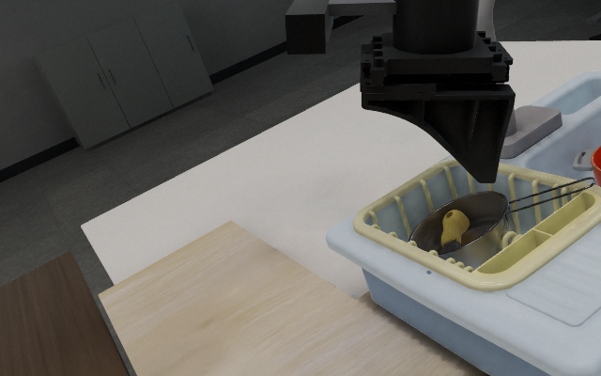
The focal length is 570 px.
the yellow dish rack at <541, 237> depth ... 0.426 metres.
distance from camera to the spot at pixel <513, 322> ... 0.360 metres.
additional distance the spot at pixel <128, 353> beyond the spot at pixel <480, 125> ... 0.232 metres.
